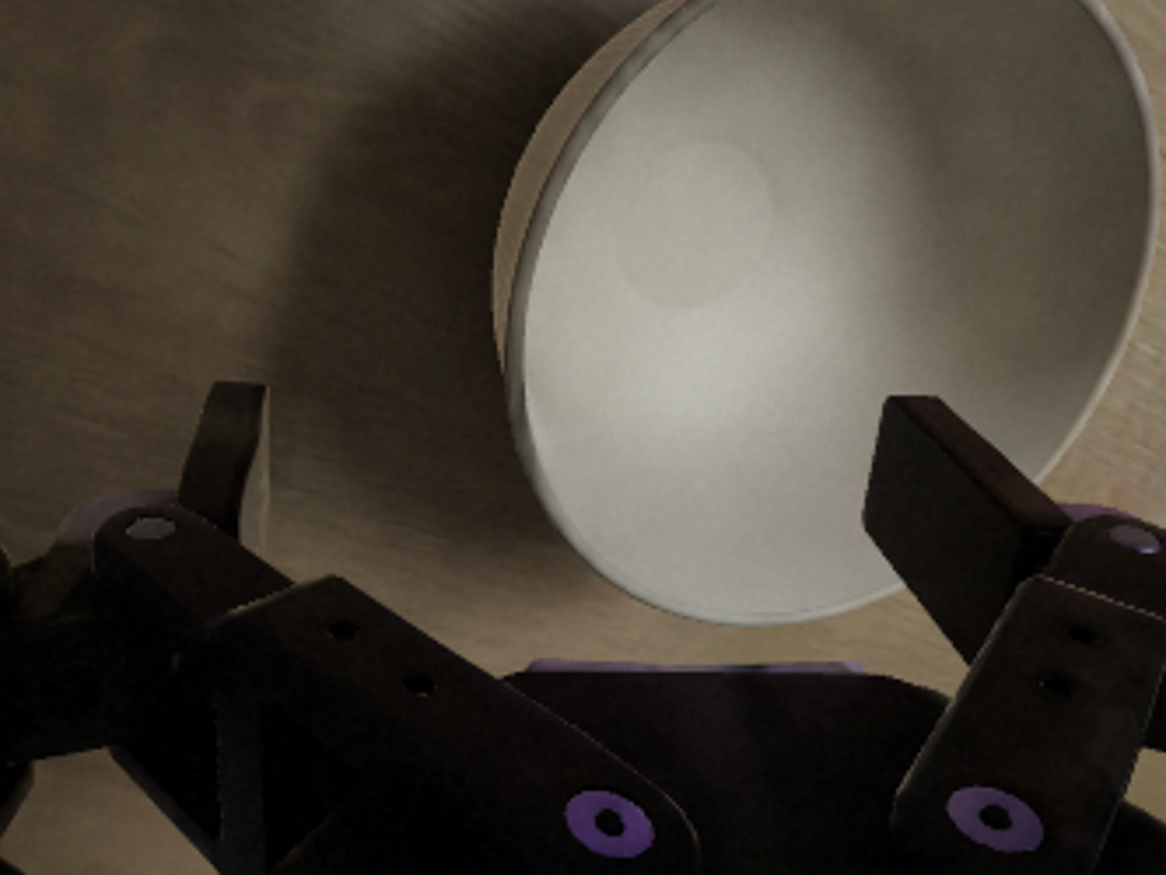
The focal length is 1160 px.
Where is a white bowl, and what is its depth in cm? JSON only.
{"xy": [978, 218], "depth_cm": 28.2}
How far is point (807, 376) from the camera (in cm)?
30.6
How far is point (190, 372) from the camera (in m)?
0.276
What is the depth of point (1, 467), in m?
0.271
